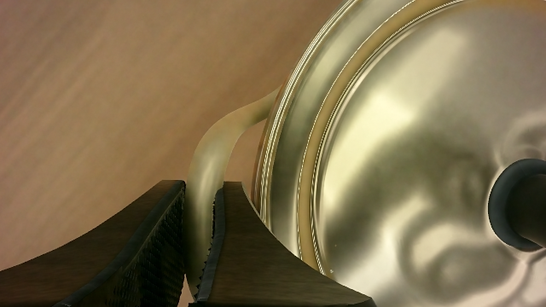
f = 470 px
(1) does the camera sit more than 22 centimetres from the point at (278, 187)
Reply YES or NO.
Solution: NO
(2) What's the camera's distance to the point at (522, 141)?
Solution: 14.2 centimetres
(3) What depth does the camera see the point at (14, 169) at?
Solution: 21.4 centimetres
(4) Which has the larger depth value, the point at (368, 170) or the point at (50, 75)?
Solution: the point at (50, 75)
